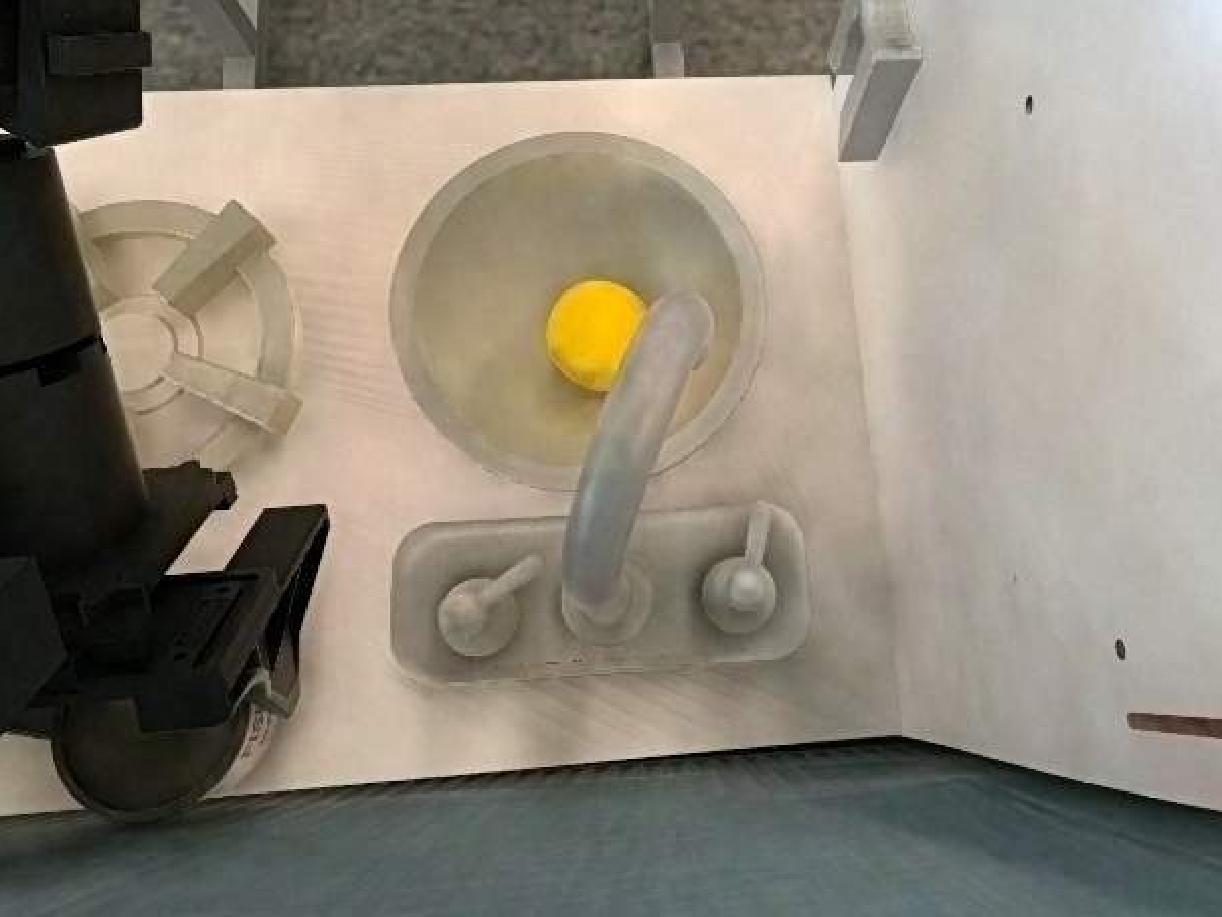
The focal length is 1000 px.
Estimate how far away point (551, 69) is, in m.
1.02
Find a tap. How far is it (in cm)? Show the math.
Location: (601, 494)
Edges: (583, 610), (682, 291)
Size in pixels = √((682 - 583)² + (610 - 291)²) = 334 px
Actual size ≈ 9.3 cm
Distance from the camera = focal length × actual size / size in pixels = 1000 × 9.3 / 334 = 27.8 cm
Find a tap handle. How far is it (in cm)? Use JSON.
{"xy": [747, 579], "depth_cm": 34.7}
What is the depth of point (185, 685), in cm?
24.6
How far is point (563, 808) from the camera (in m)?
0.31
